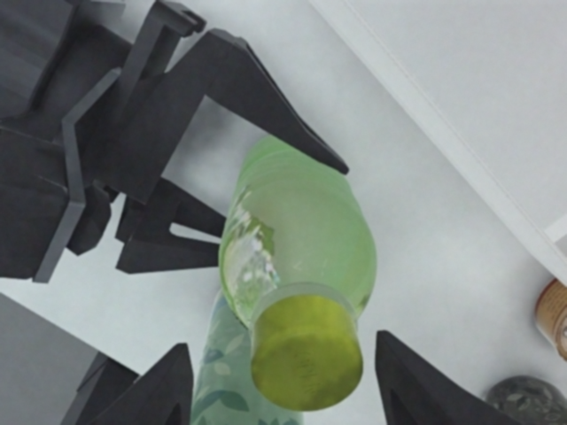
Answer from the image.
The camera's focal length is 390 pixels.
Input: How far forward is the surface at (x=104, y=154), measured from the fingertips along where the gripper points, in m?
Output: Around 0.06 m to go.
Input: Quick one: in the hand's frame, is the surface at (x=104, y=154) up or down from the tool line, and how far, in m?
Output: It's 0.04 m up in the gripper's frame.
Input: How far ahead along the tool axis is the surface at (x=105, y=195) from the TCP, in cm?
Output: Approx. 1 cm.
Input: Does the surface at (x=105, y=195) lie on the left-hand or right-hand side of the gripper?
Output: Left, judging by the image.
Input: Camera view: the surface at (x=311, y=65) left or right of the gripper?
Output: Confirmed: right.
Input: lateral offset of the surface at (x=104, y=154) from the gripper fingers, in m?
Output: From here, 0.06 m left.
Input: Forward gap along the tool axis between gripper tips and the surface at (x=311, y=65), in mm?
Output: About 147 mm, forward only.
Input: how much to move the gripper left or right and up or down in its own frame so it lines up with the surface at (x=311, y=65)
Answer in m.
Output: Move the gripper 0.02 m right and 0.07 m up.
